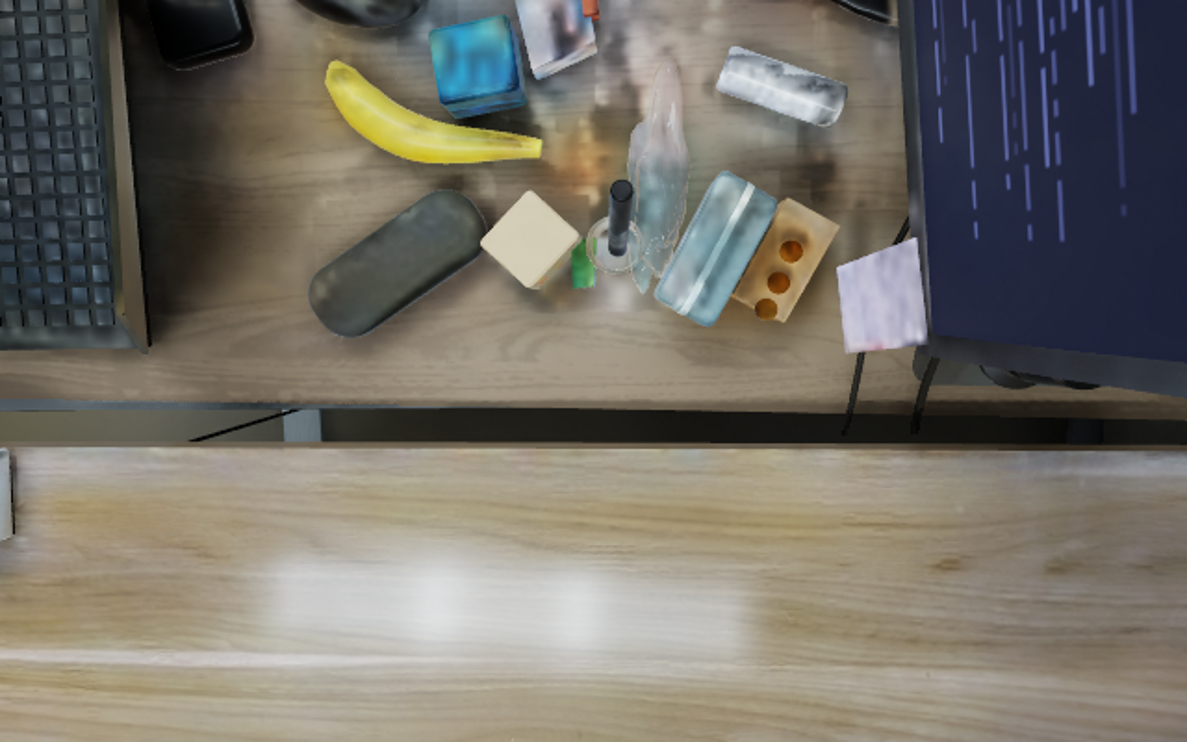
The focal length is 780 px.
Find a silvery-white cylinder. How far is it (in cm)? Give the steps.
Location: (787, 80)
Endpoints: (723, 67), (842, 108)
Size in the image = √((842 - 723)² + (108 - 67)²) = 126 px
Actual size ≈ 9.4 cm
Distance from the camera = focal length · actual size / size in the image = 780 · 9.4 / 126 = 58.2 cm
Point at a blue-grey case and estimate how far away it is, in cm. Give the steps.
Location: (707, 264)
Endpoints: (680, 313), (750, 183)
Size in the image = √((750 - 680)² + (313 - 183)²) = 148 px
Actual size ≈ 10.4 cm
Distance from the camera = focal length · actual size / size in the image = 780 · 10.4 / 148 = 54.8 cm
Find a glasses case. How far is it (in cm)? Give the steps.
Location: (414, 271)
Endpoints: (319, 319), (478, 208)
Size in the image = √((478 - 319)² + (319 - 208)²) = 194 px
Actual size ≈ 15.5 cm
Distance from the camera = focal length · actual size / size in the image = 780 · 15.5 / 194 = 62.3 cm
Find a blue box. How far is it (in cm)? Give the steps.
Location: (490, 60)
Endpoints: (469, 22), (487, 112)
Size in the image = √((487 - 469)² + (112 - 22)²) = 92 px
Actual size ≈ 6.7 cm
Distance from the camera = focal length · actual size / size in the image = 780 · 6.7 / 92 = 56.8 cm
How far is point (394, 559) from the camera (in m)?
0.61
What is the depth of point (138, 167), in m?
0.65
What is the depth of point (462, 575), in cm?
60.7
